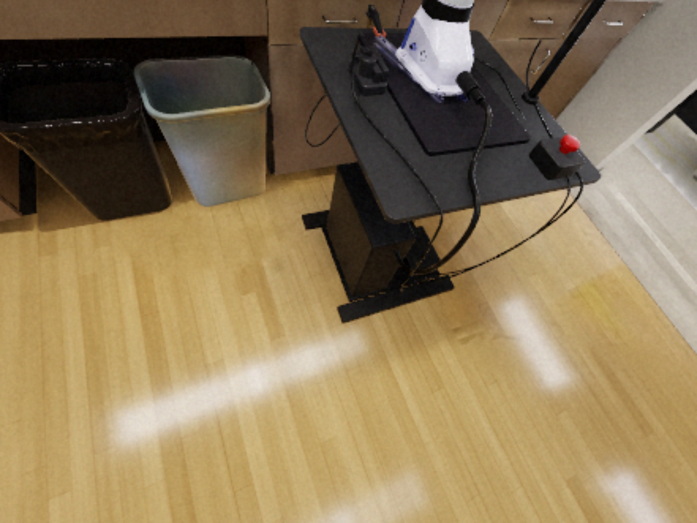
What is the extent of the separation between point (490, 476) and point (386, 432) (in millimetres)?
410

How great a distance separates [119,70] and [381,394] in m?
1.414

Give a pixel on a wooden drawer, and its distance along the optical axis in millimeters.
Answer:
(557, 16), 1300 millimeters

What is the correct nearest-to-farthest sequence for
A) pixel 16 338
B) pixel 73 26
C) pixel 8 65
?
pixel 73 26, pixel 8 65, pixel 16 338

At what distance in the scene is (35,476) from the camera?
0.975 meters

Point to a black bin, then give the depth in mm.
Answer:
[108,168], 1144 mm

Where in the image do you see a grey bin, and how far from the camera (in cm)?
(225, 89), 128.1 cm

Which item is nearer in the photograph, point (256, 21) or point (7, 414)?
point (256, 21)

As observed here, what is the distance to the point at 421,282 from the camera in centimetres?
147.4

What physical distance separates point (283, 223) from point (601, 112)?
5.992 feet

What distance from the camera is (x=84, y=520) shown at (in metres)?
0.945

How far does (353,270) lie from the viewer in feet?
4.052

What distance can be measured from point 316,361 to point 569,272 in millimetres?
1373

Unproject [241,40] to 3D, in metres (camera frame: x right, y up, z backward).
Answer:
(-0.428, 0.888, -1.343)

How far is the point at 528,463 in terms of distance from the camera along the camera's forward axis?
1.184 meters

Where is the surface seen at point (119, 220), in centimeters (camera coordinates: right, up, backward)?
(-92.8, 16.7, -138.1)

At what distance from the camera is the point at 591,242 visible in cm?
177.1

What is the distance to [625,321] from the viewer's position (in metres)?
1.557

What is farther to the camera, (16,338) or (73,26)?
(16,338)

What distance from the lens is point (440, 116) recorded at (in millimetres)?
772
